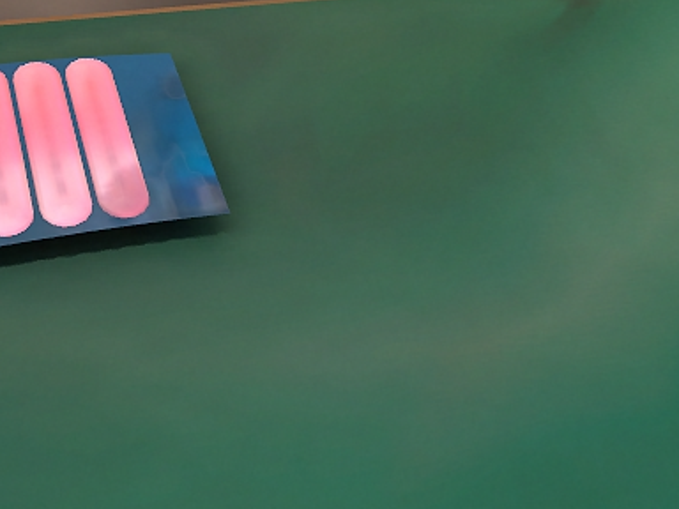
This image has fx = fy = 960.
**I'd like to know the distance between the point at [82, 99] and the point at [36, 165]. (in centimeters) Roughly is fine. Number only.**
2

**i need the depth for the point at [131, 69]
(in centimeters) Roughly is fine. Number only.**
22

**Checking: how far is the point at [82, 99] from my camera right now (centimeters)? Roughly is fine. Number only.**
21

**If I drew a straight line from the point at [131, 69] to the point at [43, 156], how long would it be (centimeters)? Roughly is fine. Number only.**
4

**distance from camera to the point at [99, 163] (centimeters)? Roughly is fine. Number only.**
20

**At what distance from the camera does the point at [9, 73] appear (centimeters)? Roughly is fine. Number only.**
21

